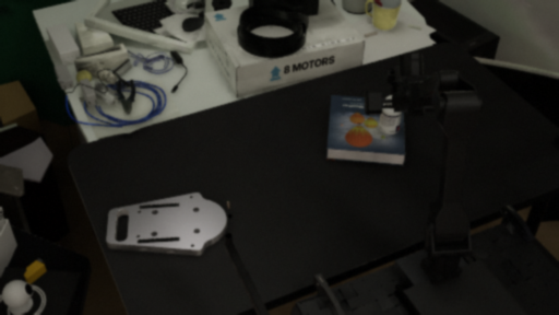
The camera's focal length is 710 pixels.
I want to know how far the blue book at pixel (349, 124) is from the camera.
(A) 7.85 metres
(B) 1.96 metres
(C) 3.92 metres
(D) 0.98 metres
Answer:
B
Tell which is farther away: the blue cable coil at pixel (126, 124) or the black keyboard at pixel (140, 15).
(A) the blue cable coil
(B) the black keyboard
Answer:
B
For this photo, is the spot at pixel (235, 298) or the coiled black strap at pixel (274, 12) closer to the camera?
(A) the coiled black strap at pixel (274, 12)
(B) the spot at pixel (235, 298)
Answer:
B
Need depth of the spot at pixel (532, 188) from the camera.
(A) 1.85 metres
(B) 1.29 metres
(C) 2.64 metres
(D) 0.91 metres
Answer:
A
0.9 metres — is the spot at pixel (295, 105) closer than that to the camera?
(A) No
(B) Yes
Answer:
A
Roughly how much farther back than the spot at pixel (411, 128) is the spot at pixel (455, 32)?
(A) 0.20 metres
(B) 1.86 metres
(C) 0.41 metres
(D) 0.88 metres
Answer:
D
Depth estimate for the spot at pixel (106, 12), please.
(A) 11.82 metres
(B) 4.07 metres
(C) 2.39 metres
(D) 6.94 metres
Answer:
C
